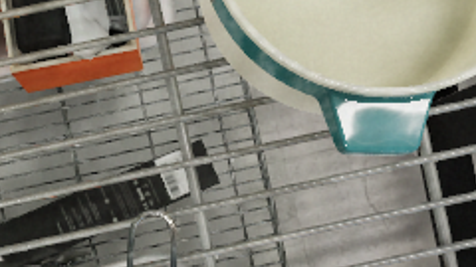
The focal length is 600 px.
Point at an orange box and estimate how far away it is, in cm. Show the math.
Position in the image: (121, 64)
Edges: (16, 80), (140, 54)
Apparent size = √((140 − 16)² + (80 − 54)²) = 127 px
Real size ≈ 13.3 cm
Distance from the camera = focal length × real size / apparent size = 600 × 13.3 / 127 = 62.8 cm
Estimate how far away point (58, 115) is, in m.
0.985
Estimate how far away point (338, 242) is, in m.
0.987
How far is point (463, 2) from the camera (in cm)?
25.4
